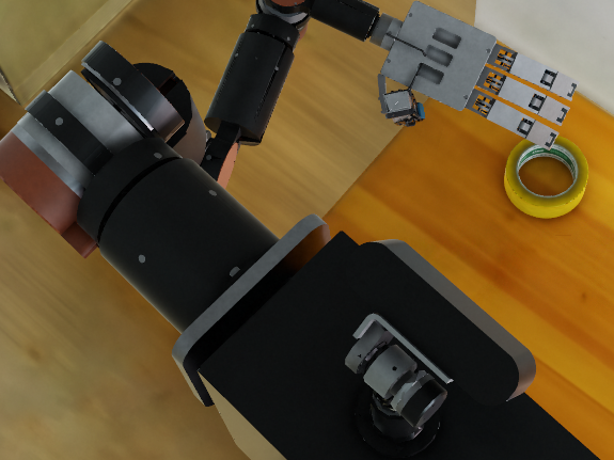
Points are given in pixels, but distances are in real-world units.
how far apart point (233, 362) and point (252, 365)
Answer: The actual distance between point (233, 362) and point (252, 365) is close to 1.7 cm.
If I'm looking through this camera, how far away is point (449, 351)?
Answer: Looking through the camera, point (449, 351) is about 99.4 cm away.
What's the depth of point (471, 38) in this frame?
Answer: In this image, the depth of point (471, 38) is roughly 166.7 cm.
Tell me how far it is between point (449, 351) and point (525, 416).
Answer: The 3D distance between point (449, 351) and point (525, 416) comes to 17.5 cm.
